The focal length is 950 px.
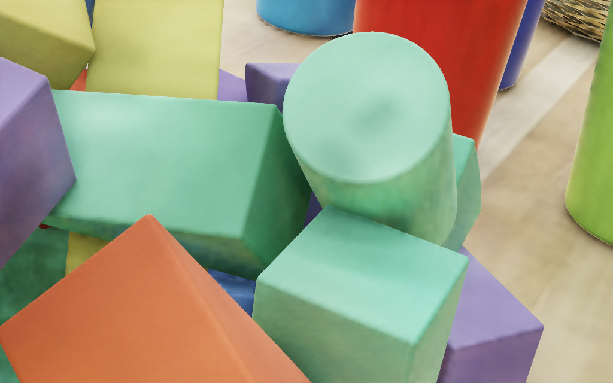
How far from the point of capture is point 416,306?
0.660ft

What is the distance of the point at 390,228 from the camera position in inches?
8.87

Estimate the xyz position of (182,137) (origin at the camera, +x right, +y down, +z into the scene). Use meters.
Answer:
(-0.031, -0.013, 0.234)

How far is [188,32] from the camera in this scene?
26.8 cm

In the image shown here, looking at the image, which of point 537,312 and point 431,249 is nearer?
point 431,249

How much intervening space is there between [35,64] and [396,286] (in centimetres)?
11.8

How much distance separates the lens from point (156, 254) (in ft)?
0.564

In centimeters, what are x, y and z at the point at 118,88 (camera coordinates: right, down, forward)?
(-5.1, -2.8, 25.9)

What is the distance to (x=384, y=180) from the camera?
8.12 inches

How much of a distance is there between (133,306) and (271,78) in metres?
0.129

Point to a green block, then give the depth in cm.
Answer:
[377, 105], 21.2 cm

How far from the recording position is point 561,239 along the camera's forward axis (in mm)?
416

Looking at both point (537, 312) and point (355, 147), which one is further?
point (537, 312)

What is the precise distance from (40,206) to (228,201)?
4.5cm

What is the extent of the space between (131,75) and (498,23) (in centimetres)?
19.8

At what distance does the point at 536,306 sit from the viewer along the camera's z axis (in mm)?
370

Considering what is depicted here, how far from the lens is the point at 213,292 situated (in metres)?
0.177

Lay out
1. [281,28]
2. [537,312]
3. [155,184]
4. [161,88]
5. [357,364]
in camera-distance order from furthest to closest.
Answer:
[281,28] → [537,312] → [161,88] → [155,184] → [357,364]
